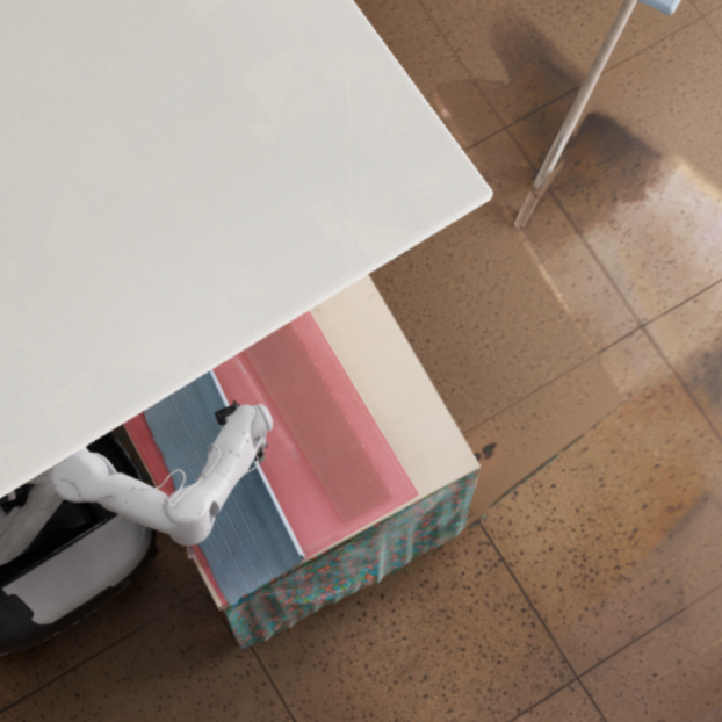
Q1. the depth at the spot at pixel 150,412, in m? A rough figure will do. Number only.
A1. 4.4

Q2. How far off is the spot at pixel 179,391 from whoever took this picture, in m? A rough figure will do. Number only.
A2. 4.4

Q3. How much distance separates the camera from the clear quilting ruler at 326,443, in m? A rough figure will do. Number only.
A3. 4.4

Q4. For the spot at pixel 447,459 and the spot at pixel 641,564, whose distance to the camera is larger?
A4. spot at pixel 641,564

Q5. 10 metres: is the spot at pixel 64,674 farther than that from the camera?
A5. No.

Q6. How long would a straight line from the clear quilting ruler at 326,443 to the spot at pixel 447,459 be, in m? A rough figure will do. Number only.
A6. 0.3

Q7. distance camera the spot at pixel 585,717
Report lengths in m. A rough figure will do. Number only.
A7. 4.9

